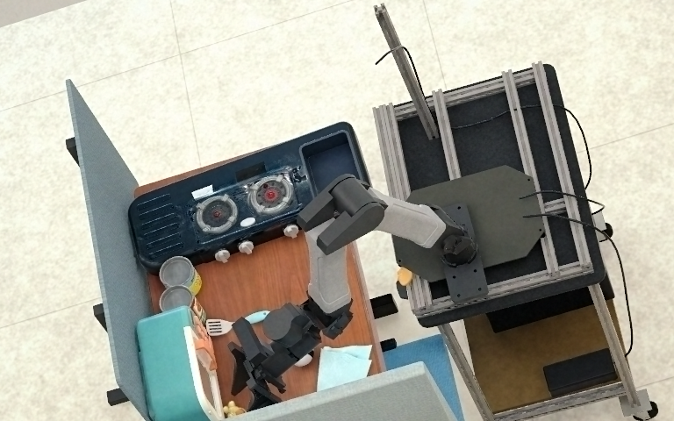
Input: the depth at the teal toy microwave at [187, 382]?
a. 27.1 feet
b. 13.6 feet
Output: b
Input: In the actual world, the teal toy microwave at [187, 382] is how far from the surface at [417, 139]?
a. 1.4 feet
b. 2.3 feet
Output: b
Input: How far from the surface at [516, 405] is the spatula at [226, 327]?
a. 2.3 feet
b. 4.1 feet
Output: a
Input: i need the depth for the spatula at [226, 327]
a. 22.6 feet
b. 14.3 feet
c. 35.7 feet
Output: b
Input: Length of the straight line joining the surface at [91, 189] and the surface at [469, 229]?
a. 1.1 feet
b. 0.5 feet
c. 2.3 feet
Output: c
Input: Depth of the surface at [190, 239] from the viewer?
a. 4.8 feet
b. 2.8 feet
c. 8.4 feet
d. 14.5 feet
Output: d
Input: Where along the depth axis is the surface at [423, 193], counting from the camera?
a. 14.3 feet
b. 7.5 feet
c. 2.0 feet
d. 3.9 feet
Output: a
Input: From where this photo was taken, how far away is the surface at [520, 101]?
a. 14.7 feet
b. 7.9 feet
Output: a
